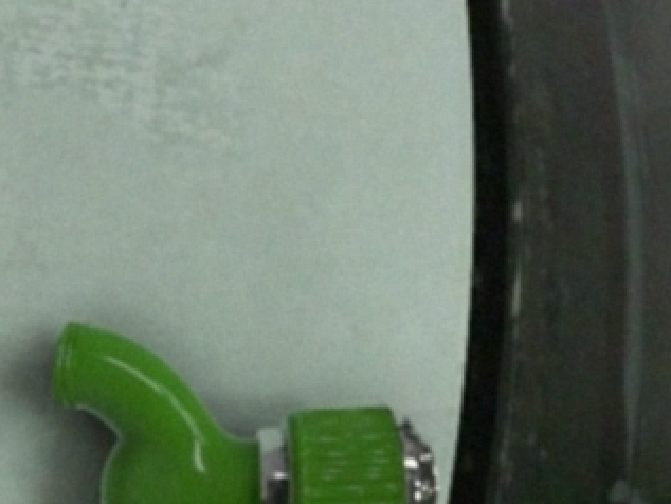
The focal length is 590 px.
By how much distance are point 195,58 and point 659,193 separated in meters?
0.172

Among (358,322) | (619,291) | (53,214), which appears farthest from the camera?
(619,291)

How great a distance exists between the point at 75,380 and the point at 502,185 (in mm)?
139

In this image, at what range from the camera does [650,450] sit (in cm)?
18.5

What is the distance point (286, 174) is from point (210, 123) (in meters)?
0.025

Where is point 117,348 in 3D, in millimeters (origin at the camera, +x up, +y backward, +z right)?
(-21, -118, -46)

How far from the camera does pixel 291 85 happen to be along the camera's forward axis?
0.535 feet

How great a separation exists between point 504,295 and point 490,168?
41 millimetres

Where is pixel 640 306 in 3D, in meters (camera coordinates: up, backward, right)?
(-0.018, -0.191, 0.108)

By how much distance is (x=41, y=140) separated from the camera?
0.447 ft

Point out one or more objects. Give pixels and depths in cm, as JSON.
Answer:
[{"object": "green water faucet", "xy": [170, 462], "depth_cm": 11.2}]

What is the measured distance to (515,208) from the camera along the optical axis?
0.181 m

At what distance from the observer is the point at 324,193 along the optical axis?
161mm

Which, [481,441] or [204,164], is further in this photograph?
[481,441]

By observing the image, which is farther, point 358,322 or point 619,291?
point 619,291

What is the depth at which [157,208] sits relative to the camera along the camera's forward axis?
14.4cm

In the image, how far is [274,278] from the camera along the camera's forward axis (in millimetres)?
152

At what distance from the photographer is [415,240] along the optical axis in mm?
168
